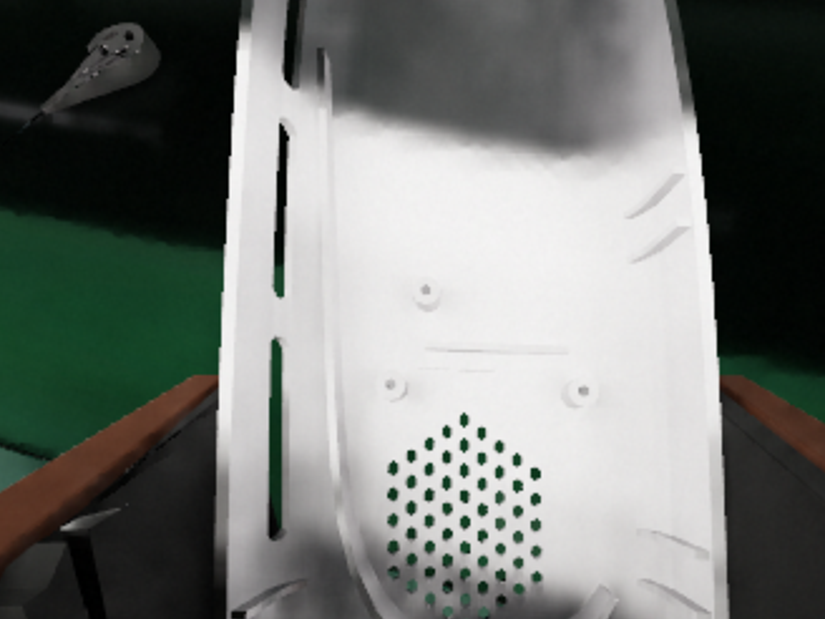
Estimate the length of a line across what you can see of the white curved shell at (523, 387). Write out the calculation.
Real size ≈ 5.3 cm
Endpoints: (219, 387), (719, 387)
Apparent size = 719 − 219 = 500 px
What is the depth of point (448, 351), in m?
0.07
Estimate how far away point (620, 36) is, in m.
0.07
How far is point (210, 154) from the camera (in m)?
0.35
